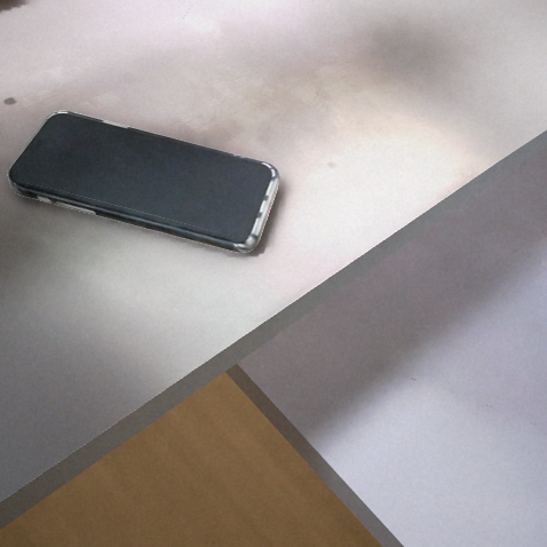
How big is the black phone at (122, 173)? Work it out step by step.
Actual span ~ 14.1 cm
Edge pixels: (24, 147), (269, 212)
Apparent span = sqrt((269 - 24)**2 + (212 - 147)**2) = 253 px
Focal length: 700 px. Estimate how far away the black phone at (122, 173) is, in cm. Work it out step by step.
Depth = focal length * actual span / apparent span = 700 * 14.1 / 253 = 39.0 cm
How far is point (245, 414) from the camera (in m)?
1.044
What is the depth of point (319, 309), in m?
0.487
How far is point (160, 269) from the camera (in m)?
0.363
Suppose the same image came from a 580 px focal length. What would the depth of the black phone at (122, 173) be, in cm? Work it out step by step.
Depth = focal length * actual span / apparent span = 580 * 14.1 / 253 = 32.3 cm
